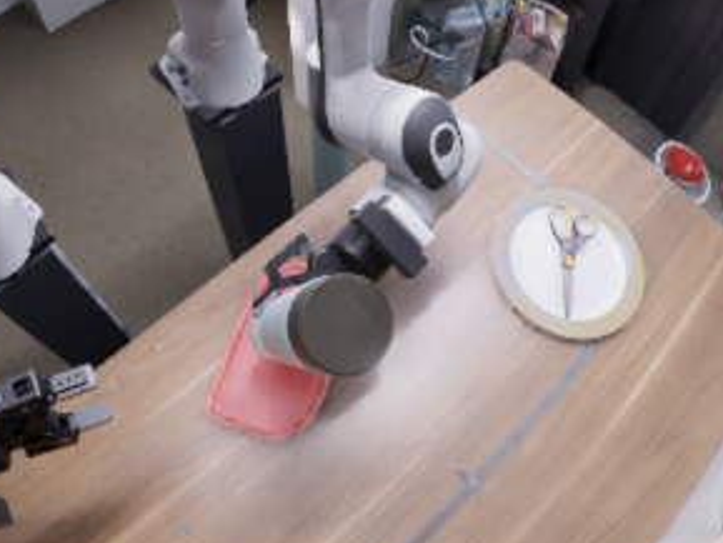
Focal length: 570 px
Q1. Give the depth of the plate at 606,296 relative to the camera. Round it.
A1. Estimated at 0.84 m.

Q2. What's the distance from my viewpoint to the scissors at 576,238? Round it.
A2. About 0.86 m from the camera.

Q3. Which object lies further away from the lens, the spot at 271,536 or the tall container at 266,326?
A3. My answer is the spot at 271,536.

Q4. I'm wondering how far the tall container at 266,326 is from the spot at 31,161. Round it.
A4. I get 1.92 m.

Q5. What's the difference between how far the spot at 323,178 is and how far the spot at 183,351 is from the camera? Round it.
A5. The spot at 323,178 sits 0.94 m further back.

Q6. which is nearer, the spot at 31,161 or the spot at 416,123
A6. The spot at 416,123 is nearer the lens.

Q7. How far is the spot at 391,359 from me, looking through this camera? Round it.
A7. The camera is 0.78 m from the spot at 391,359.

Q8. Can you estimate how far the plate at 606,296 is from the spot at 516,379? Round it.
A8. About 0.21 m apart.

